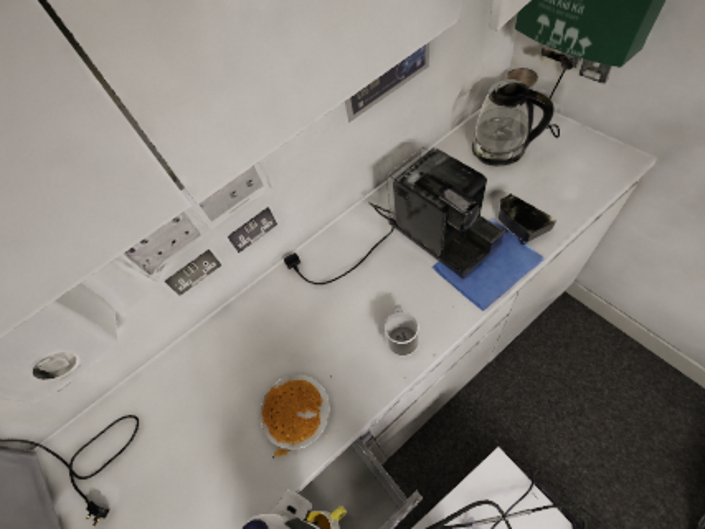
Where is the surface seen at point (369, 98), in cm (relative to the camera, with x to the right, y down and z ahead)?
(4.4, -46.8, 112.8)

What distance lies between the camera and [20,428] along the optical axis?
1.023m

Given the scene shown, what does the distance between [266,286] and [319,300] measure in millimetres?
188

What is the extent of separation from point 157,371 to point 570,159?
1.490 metres

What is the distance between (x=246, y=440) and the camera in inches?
40.82

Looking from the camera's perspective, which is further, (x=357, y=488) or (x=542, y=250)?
(x=542, y=250)

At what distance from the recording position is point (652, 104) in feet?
4.028

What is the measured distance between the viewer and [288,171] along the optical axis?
109.6 cm

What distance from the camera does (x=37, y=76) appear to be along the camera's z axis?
0.396 meters

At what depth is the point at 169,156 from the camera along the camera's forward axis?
53.9cm

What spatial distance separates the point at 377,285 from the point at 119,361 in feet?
2.578

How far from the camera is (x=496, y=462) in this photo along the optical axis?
106.4 cm

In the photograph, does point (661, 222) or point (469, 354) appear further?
point (661, 222)

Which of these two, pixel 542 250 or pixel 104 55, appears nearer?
pixel 104 55

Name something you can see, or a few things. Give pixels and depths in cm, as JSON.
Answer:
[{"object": "plate", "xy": [316, 407], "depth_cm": 105.2}, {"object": "glass kettle", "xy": [507, 109], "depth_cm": 123.6}, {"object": "socket", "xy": [236, 238], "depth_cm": 112.2}, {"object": "black coffee machine", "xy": [431, 182], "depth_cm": 106.9}, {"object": "blue cloth", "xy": [487, 291], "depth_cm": 115.7}]

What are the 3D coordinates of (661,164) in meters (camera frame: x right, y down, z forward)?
(0.974, -0.316, 1.321)

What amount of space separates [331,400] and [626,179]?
1.133 m

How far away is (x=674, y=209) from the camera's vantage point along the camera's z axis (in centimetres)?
138.3
